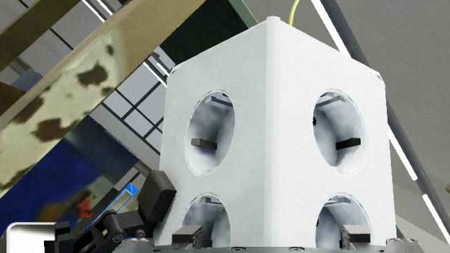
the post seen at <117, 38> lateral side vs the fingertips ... left
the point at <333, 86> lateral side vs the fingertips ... right
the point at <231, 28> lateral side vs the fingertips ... left
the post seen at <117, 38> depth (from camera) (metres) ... 0.381
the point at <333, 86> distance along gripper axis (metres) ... 0.026
